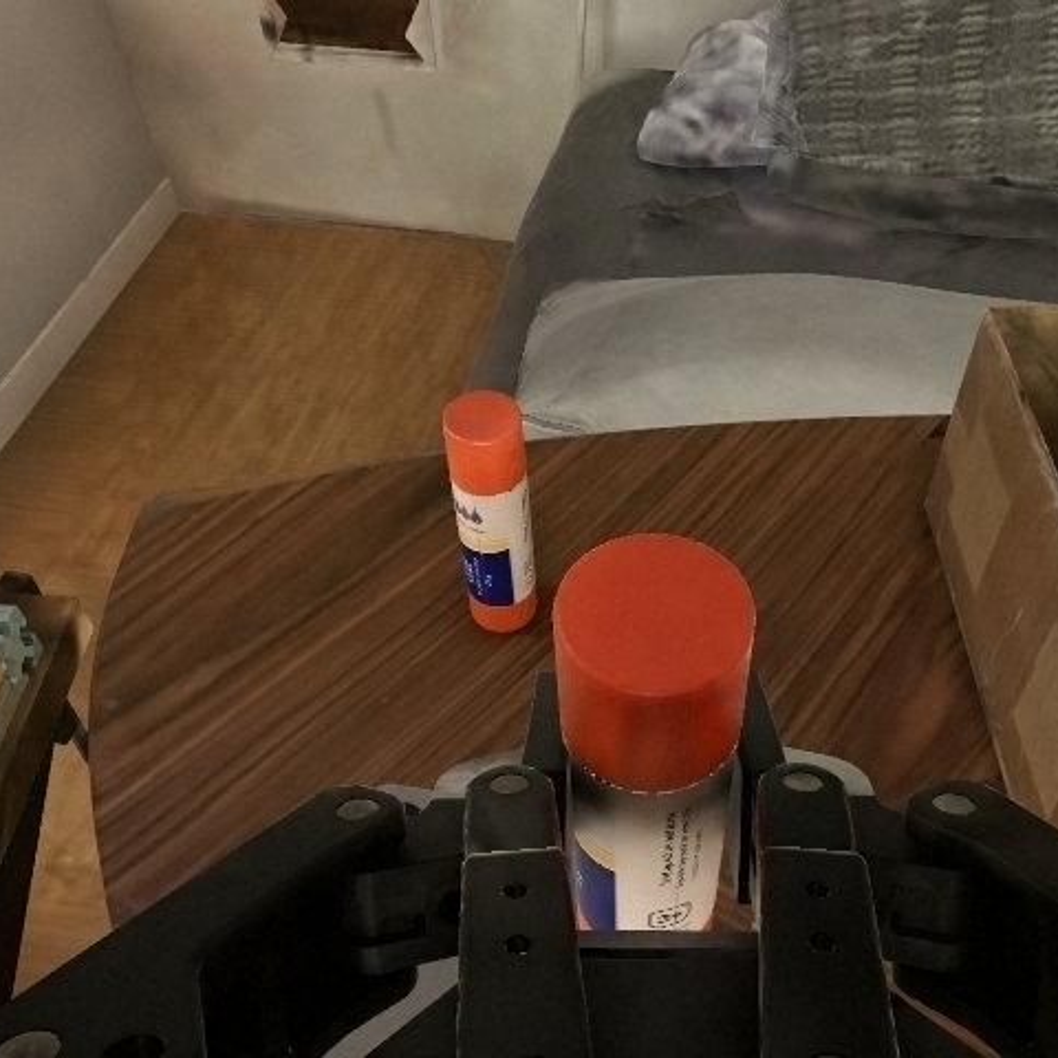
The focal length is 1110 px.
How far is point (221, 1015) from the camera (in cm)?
12.7
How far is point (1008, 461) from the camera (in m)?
0.382
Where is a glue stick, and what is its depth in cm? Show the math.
Location: (492, 591)
Edges: (463, 559), (533, 551)
Size in pixels = √((533 − 463)² + (559 − 551)²) = 70 px
True size ≈ 2.6 cm
Depth = focal length × true size / size in pixels = 1110 × 2.6 / 70 = 41.2 cm
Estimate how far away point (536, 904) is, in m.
0.115
